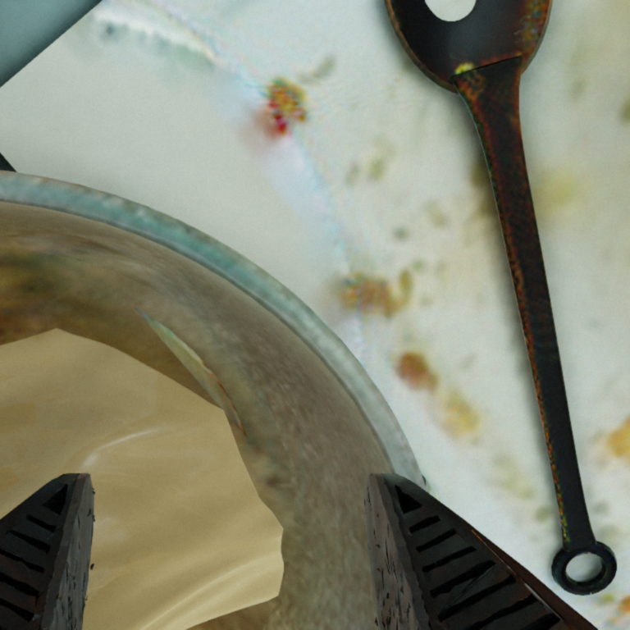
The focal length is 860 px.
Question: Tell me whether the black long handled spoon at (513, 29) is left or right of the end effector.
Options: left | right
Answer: right

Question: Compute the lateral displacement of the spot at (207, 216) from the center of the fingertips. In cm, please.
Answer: left by 0.4 centimetres

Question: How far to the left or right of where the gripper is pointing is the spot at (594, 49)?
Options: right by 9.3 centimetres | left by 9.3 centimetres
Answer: right by 9.3 centimetres

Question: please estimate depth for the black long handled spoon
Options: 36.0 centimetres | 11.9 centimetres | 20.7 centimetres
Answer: 20.7 centimetres

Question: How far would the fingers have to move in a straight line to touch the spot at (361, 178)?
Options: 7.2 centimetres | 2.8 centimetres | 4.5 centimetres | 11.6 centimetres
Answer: 11.6 centimetres

